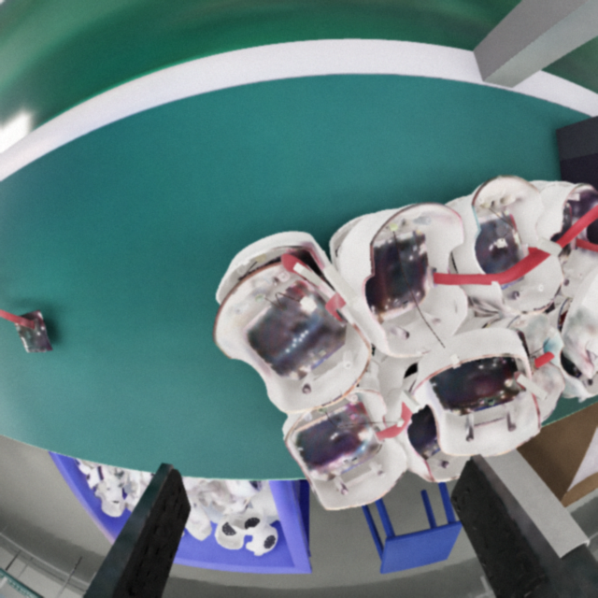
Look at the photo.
The straight-line distance between the gripper tips and the white housing at (462, 389) is 12.3 centimeters.
Right now, point (136, 153) is 29.6 centimeters from the gripper tips.
The lateral offset of point (465, 354) from the gripper fingertips is 7.2 centimeters to the right.
In the gripper's forward direction, the gap from the tips to point (465, 354) measures 5.2 centimeters.
With respect to the gripper tips, the lateral displacement of point (299, 33) is 0.9 centimeters to the left.
